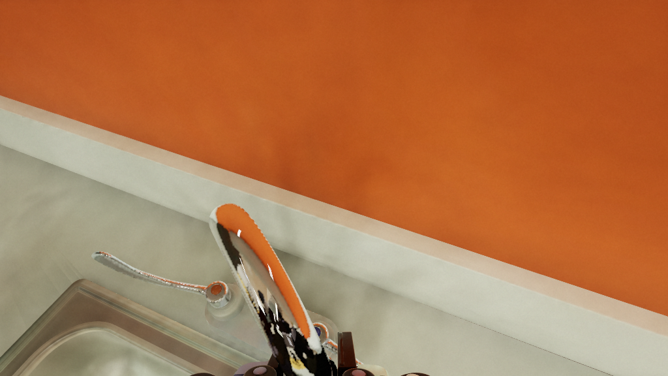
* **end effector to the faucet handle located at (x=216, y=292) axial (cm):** 13
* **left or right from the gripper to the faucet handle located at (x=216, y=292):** left
